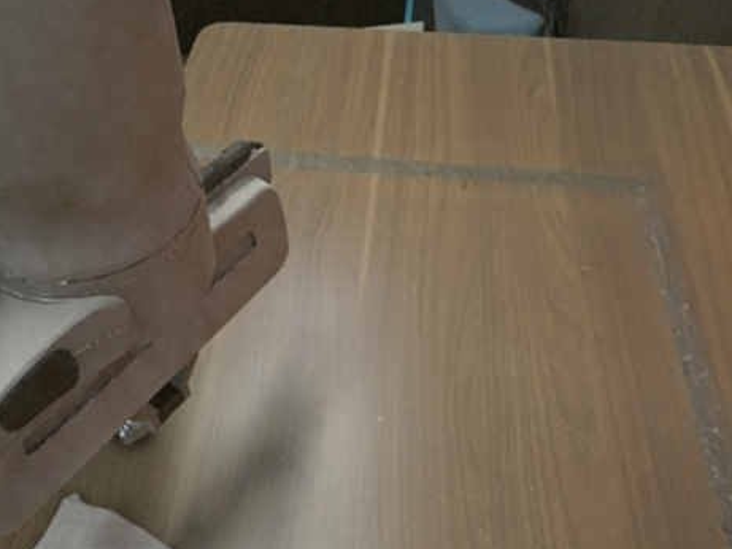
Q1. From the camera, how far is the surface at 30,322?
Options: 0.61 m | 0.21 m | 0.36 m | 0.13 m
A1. 0.21 m

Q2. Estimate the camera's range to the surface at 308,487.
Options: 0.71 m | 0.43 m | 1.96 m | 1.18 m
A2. 0.43 m

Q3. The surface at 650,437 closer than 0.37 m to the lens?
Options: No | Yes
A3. No

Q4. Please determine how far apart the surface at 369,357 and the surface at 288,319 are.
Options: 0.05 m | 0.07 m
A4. 0.07 m

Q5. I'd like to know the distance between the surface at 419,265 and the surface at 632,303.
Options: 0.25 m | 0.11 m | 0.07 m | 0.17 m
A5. 0.17 m

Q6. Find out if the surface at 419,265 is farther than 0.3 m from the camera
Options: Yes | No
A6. Yes

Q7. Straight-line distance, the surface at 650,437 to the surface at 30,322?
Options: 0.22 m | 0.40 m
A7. 0.40 m

